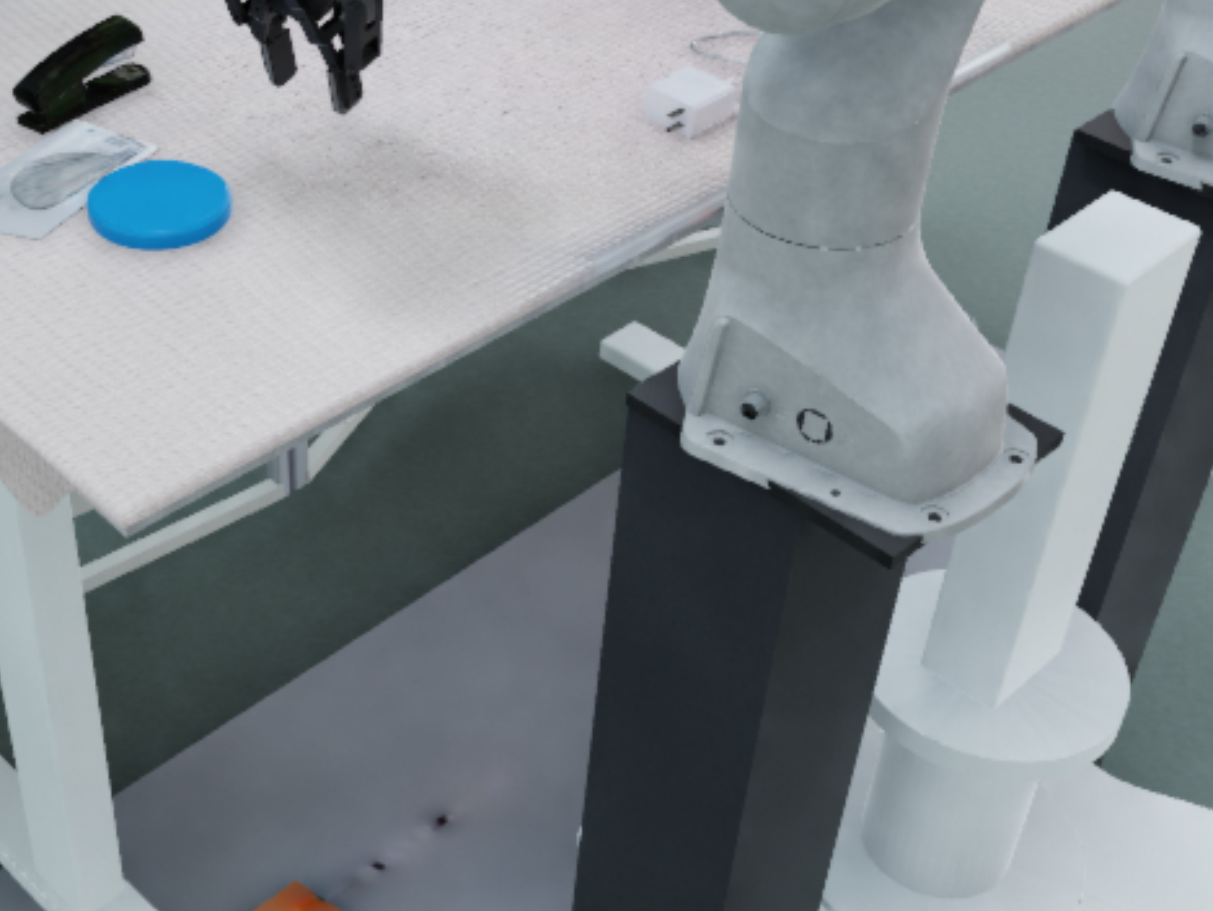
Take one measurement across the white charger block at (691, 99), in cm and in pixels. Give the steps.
Physical size ≈ 6.3 cm
Edge pixels: (651, 119), (726, 82)
Size in pixels = sqrt((726 - 651)^2 + (119 - 82)^2) = 84 px
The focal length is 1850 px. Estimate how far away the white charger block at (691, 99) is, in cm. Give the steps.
Depth = focal length * physical size / size in pixels = 1850 * 6.3 / 84 = 138.8 cm
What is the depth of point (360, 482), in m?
2.267
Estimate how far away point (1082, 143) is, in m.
1.407
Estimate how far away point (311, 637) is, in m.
2.061
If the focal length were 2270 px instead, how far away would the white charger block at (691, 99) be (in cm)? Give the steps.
Depth = focal length * physical size / size in pixels = 2270 * 6.3 / 84 = 170.2 cm
